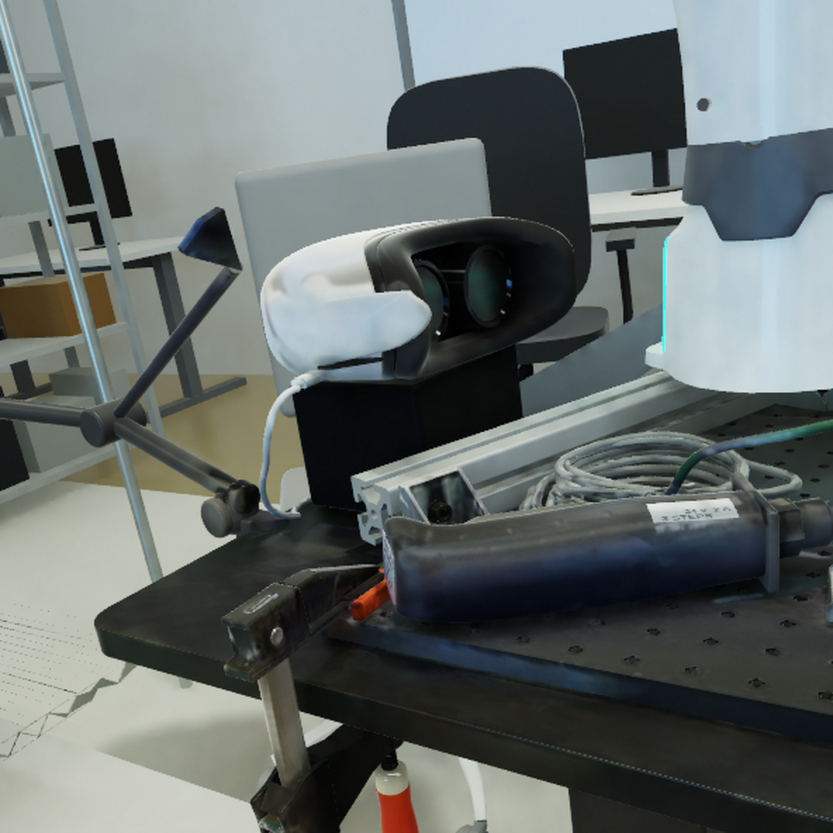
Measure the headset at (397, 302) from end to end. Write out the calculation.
Physical size ~ 20.4 cm
Edge pixels: (264, 325), (576, 273)
Size in pixels = sqrt((576 - 264)**2 + (325 - 273)**2) = 316 px
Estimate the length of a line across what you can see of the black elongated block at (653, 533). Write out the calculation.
Physical size ~ 4.7 cm
Edge pixels: (650, 496), (660, 597)
Size in pixels = sqrt((660 - 650)**2 + (597 - 496)**2) = 101 px
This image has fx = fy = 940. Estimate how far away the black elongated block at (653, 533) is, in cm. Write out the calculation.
Depth = focal length * physical size / size in pixels = 940 * 4.7 / 101 = 43.7 cm
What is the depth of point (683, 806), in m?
0.34
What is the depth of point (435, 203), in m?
1.59
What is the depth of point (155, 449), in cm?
69.8
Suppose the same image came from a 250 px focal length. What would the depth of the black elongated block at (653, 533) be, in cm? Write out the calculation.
Depth = focal length * physical size / size in pixels = 250 * 4.7 / 101 = 11.6 cm
